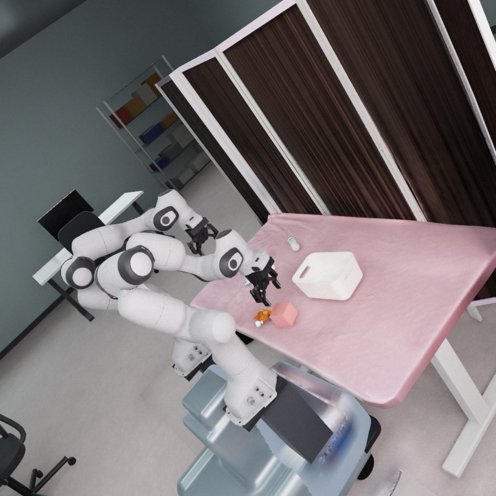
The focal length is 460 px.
Prompt: What's the minimum gripper opening that fits around the white basket seen at <335, 267>?
Response: 0.19 metres

Prompt: To grasp the red block seen at <285, 316>, what opening width is needed?
Response: 0.10 metres

Prompt: If I'm looking through this camera, how far away is the red block seen at <285, 316>?
Response: 1.78 metres

Prompt: Before I go further, how long is the white basket seen at <335, 267>?
Response: 0.28 metres

Prompt: Give me the range from the camera to the white basket seen at <335, 267>.
Response: 1.86 metres

